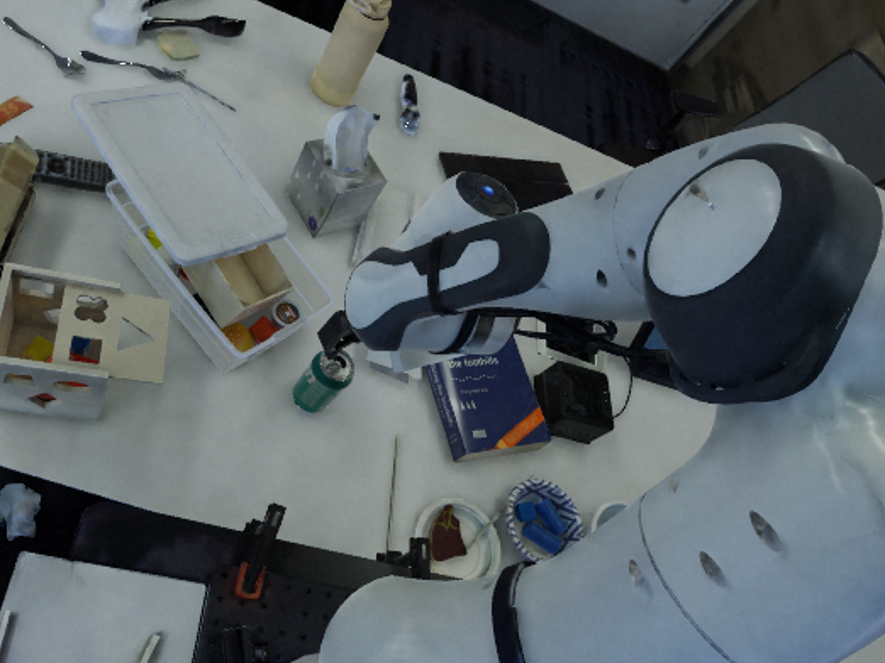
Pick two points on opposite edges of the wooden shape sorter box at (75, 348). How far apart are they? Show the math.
Actual span: about 19.2 cm
Opposite edges: (63, 416), (89, 278)
Span in pixels = sqrt((89 - 63)^2 + (416 - 278)^2) = 140 px
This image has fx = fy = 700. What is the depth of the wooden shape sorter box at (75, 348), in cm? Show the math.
Distance = focal length * actual span / span in pixels = 700 * 19.2 / 140 = 96.0 cm
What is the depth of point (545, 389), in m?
1.289
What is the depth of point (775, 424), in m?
0.309
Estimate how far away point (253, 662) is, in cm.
73.6
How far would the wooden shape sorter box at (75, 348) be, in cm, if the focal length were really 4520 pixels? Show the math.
Distance = focal length * actual span / span in pixels = 4520 * 19.2 / 140 = 619.9 cm
